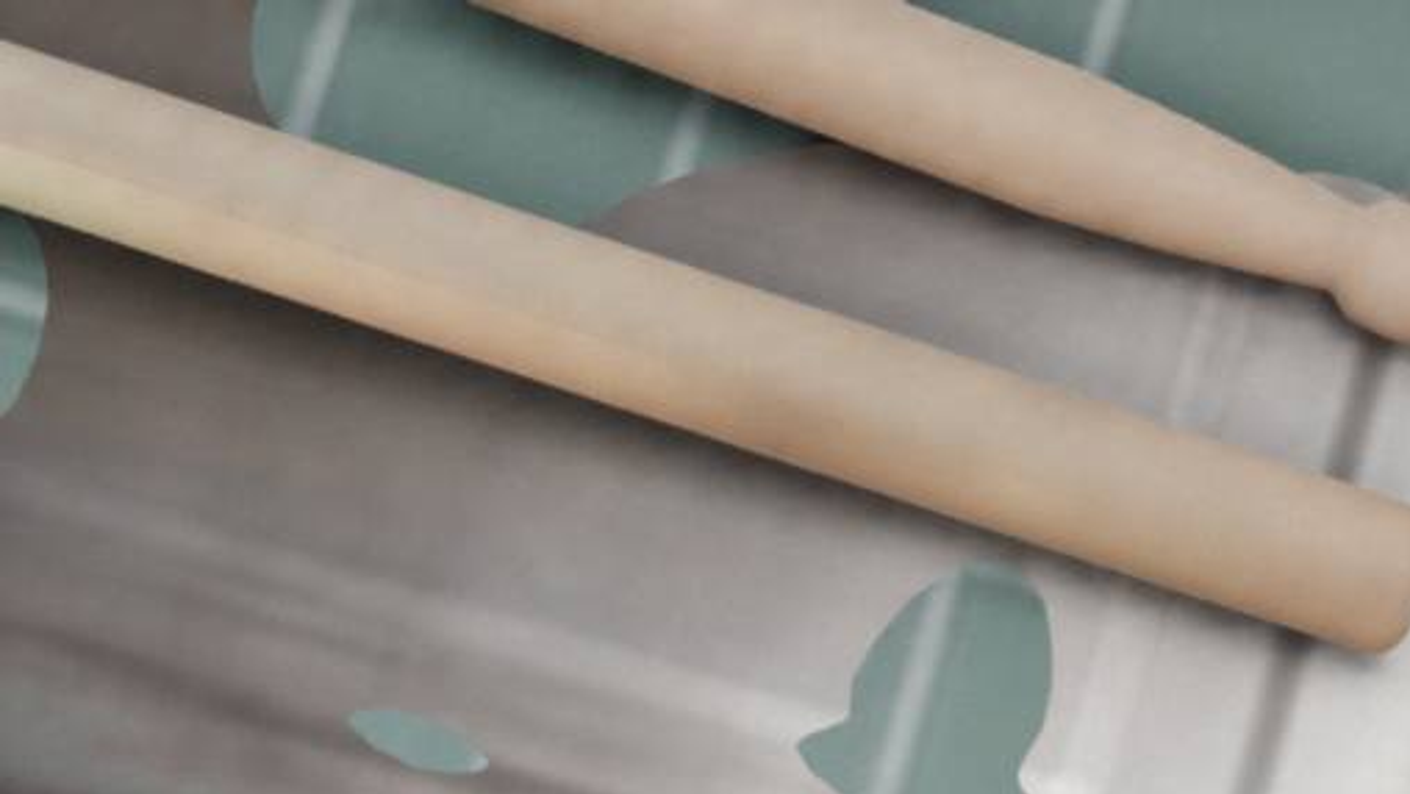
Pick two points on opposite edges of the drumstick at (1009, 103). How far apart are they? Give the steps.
True span ~ 1.5 cm
Opposite edges: (977, 191), (1030, 50)
Apparent span = sqrt((1030 - 977)**2 + (191 - 50)**2) = 151 px
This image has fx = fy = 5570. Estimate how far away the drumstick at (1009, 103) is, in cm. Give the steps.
Depth = focal length * true span / apparent span = 5570 * 1.5 / 151 = 55.3 cm
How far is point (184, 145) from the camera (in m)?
0.551
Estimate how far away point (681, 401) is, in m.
0.553
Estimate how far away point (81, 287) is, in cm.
57.2
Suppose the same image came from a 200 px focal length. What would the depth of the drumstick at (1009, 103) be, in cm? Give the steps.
Depth = focal length * true span / apparent span = 200 * 1.5 / 151 = 2.0 cm
